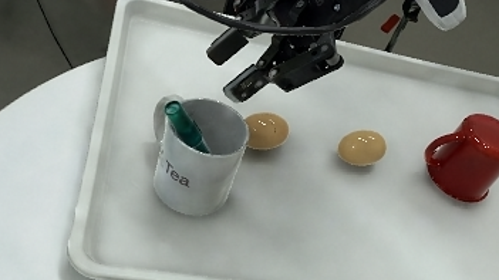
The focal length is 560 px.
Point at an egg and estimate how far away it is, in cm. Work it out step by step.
Location: (350, 149)
Edges: (336, 147), (386, 147)
Size in the image = 386 - 336 = 50 px
Real size ≈ 6.2 cm
Distance = focal length * real size / size in the image = 560 * 6.2 / 50 = 69.4 cm
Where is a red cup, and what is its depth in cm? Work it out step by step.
Location: (479, 149)
Edges: (442, 190), (497, 119)
Size in the image = sqrt((497 - 442)^2 + (190 - 119)^2) = 90 px
Real size ≈ 11.2 cm
Distance = focal length * real size / size in the image = 560 * 11.2 / 90 = 69.7 cm
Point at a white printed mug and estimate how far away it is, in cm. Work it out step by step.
Location: (191, 179)
Edges: (201, 98), (201, 215)
Size in the image = 215 - 98 = 117 px
Real size ≈ 12.3 cm
Distance = focal length * real size / size in the image = 560 * 12.3 / 117 = 58.9 cm
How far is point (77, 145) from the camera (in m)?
0.620
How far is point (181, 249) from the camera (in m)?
0.571
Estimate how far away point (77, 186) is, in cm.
58.7
